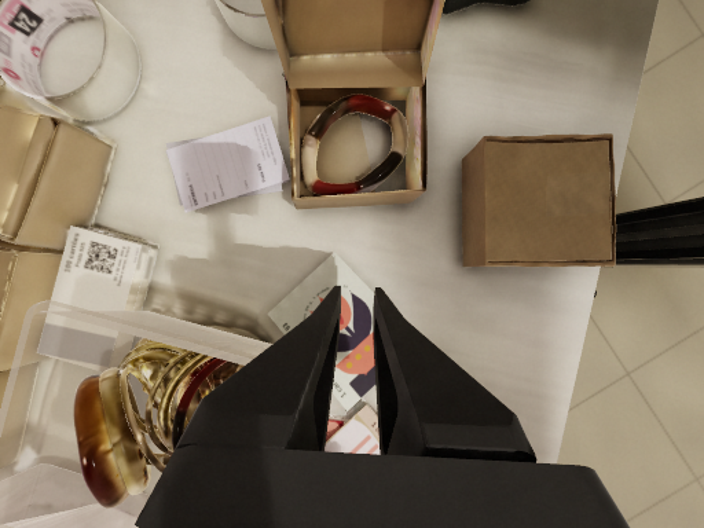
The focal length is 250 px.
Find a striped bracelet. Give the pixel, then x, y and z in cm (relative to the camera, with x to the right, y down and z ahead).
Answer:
[334,189], at (-1.1, -5.0, 16.4)

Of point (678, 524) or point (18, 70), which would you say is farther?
point (678, 524)

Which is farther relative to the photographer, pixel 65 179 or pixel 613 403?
pixel 613 403

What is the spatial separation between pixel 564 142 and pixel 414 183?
9.0 cm

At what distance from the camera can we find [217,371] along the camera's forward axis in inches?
6.28

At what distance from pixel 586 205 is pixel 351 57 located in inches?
6.31

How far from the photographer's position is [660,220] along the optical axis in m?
0.413

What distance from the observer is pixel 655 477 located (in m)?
0.897

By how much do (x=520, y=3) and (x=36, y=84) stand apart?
35.1cm

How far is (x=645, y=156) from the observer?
90.4cm

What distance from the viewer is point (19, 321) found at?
6.14 inches

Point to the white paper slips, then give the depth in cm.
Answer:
[204, 179], 17.7 cm

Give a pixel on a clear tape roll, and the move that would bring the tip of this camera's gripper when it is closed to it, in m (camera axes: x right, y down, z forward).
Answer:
(21, 70), offset (-0.235, -0.151, 0.053)

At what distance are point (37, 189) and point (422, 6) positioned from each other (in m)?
0.239

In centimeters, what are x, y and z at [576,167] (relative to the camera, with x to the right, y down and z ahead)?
(12.9, -5.6, 14.2)

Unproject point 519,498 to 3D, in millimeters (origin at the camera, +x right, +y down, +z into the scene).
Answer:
(25, 35, 36)

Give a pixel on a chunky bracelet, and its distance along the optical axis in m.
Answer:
(101, 481), 0.118 m

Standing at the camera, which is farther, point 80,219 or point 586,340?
point 586,340

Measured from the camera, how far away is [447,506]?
3.6cm

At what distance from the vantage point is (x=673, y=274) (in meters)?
0.900

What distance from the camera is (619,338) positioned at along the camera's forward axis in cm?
90.3

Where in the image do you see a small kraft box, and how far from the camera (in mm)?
(547,190), 142 mm
